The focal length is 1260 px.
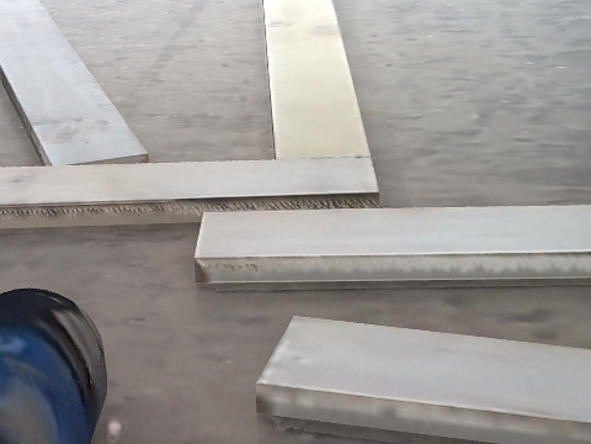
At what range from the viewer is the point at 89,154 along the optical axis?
1041 millimetres

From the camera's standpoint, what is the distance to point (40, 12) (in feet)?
4.712

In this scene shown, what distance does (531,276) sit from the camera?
87.1 cm

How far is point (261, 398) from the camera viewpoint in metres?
0.723

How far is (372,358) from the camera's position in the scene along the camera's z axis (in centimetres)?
74.2

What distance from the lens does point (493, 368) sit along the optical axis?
0.730 m

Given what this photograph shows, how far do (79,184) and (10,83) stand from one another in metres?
0.271

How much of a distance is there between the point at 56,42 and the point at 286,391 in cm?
72.1

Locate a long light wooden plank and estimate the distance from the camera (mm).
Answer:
(337, 247), 877 mm

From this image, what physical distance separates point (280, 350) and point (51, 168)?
0.346 metres

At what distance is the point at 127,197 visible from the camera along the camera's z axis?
0.960m

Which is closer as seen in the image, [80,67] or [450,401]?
[450,401]

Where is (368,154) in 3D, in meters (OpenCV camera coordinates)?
(0.060, -0.055, 1.030)

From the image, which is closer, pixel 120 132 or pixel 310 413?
pixel 310 413

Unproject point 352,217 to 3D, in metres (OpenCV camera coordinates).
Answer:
(0.042, -0.003, 0.920)

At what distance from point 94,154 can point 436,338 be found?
15.60 inches

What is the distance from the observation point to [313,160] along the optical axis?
1020mm

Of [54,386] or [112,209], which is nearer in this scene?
[54,386]
